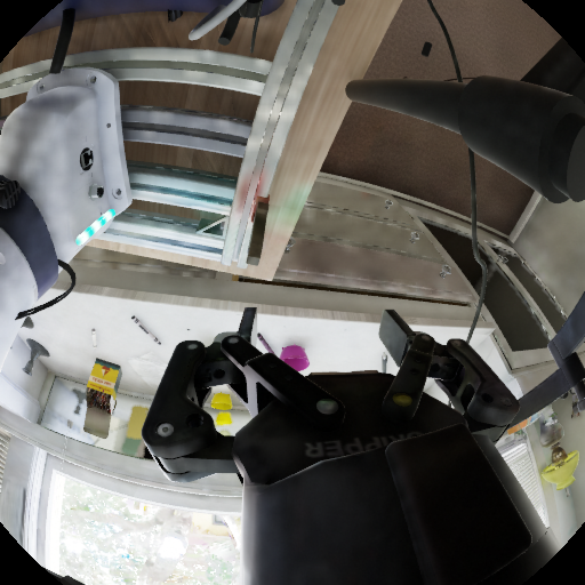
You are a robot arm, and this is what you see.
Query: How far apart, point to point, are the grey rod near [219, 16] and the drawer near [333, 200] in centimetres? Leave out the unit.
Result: 81.1
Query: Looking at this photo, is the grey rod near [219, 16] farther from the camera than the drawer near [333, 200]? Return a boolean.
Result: False
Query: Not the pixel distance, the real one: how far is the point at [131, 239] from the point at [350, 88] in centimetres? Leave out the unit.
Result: 32.6
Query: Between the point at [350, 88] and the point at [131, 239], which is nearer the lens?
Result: point at [350, 88]
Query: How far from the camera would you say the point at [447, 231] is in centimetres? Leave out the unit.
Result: 105.0
